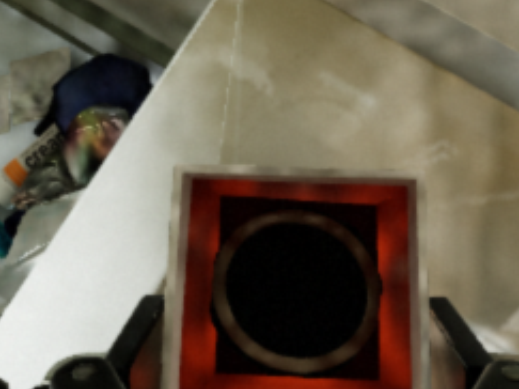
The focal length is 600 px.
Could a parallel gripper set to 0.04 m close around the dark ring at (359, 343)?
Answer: no
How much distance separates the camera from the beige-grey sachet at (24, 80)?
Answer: The camera is 0.540 m from the beige-grey sachet at (24, 80).
